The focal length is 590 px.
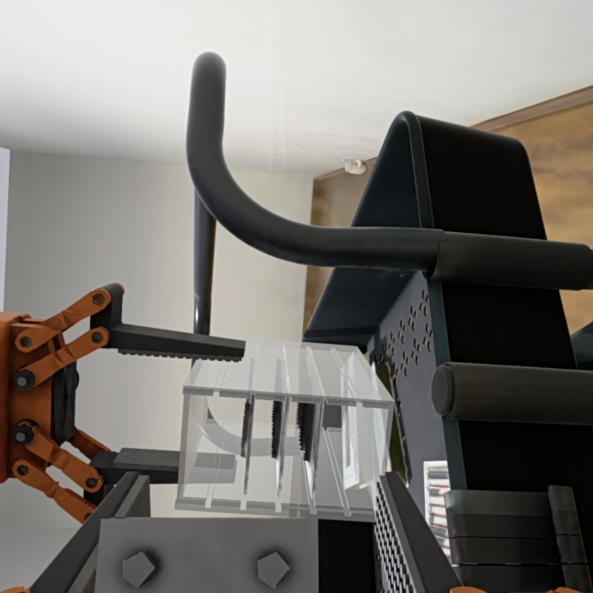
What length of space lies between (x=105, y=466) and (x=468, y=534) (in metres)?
0.188

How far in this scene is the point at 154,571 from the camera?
0.236 feet

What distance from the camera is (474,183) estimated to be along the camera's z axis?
0.294m

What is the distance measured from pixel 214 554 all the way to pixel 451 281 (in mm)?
211

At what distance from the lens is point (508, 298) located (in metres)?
0.267

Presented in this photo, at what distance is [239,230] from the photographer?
252 mm

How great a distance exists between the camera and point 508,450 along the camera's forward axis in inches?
9.16

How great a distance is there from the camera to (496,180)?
299mm

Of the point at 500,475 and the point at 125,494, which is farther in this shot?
the point at 500,475

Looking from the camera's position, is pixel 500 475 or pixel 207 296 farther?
pixel 207 296

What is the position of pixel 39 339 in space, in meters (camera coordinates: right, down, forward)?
(-0.127, 0.021, 0.291)

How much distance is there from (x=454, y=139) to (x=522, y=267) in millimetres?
83

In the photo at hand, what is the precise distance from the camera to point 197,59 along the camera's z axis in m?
0.300

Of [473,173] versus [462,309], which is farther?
[473,173]

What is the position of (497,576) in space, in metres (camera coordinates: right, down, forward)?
(0.070, 0.097, 0.205)

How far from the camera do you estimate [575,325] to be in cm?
135.4

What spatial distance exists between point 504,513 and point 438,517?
0.642 ft
